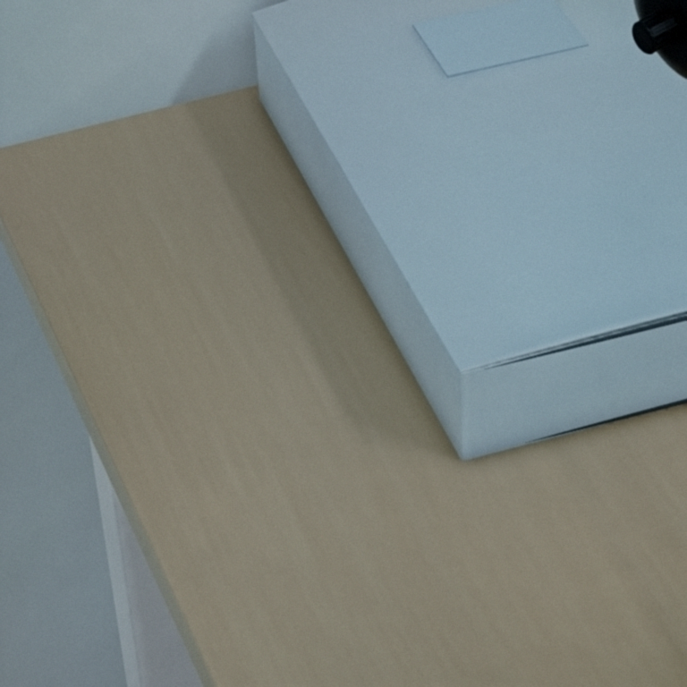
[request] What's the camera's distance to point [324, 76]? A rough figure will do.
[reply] 1.3 m, roughly.
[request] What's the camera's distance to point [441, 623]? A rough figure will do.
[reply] 1.0 m, roughly.
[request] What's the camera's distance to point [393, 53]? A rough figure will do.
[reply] 1.3 m, roughly.
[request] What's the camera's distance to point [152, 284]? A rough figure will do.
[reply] 1.2 m, roughly.
